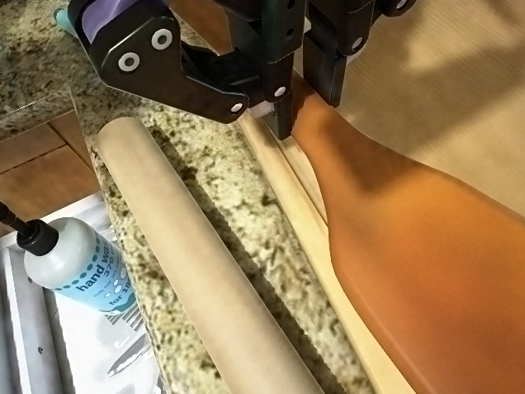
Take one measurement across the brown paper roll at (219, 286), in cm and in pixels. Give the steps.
Real span: about 4.6 cm
Endpoints: (185, 310), (243, 271)
Apparent span = sqrt((243 - 185)^2 + (310 - 271)^2) = 70 px
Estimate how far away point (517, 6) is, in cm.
29.7
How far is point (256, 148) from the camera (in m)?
0.290
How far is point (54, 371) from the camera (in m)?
0.360
